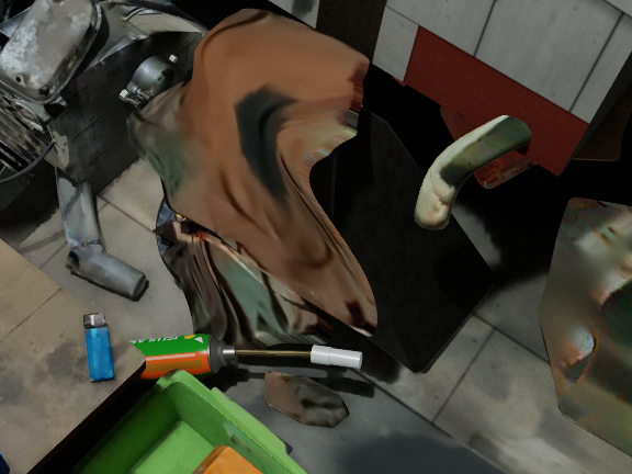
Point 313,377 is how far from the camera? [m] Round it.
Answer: 1.3
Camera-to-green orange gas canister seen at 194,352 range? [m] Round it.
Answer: 1.2
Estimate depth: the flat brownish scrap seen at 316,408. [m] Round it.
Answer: 1.2
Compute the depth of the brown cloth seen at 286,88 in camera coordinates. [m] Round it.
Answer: 1.0
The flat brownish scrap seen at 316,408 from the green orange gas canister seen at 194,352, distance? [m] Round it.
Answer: 0.2
